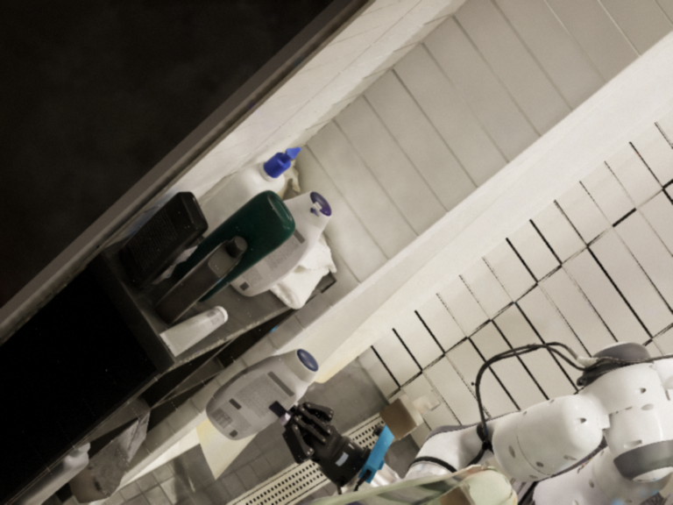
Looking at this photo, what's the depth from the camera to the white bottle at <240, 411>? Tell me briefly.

Around 14.4 feet.

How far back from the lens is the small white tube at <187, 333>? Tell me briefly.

It's 13.3 feet away.

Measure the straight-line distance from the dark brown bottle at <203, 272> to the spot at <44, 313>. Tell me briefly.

I'd say 1.0 feet.

